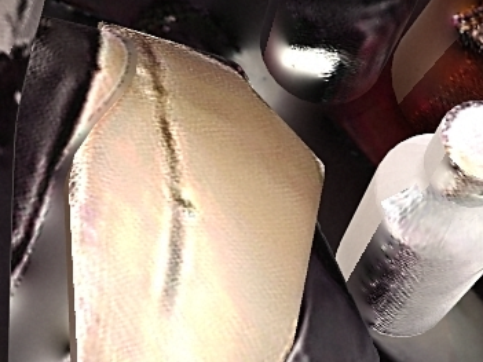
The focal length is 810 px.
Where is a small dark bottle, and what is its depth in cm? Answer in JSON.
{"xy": [337, 3], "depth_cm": 29.1}
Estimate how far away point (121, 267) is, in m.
0.23
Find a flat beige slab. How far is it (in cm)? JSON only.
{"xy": [146, 247], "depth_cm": 23.0}
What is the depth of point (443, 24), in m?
0.29
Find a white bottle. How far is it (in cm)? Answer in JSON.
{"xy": [430, 269], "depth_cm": 24.3}
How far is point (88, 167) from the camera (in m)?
0.25
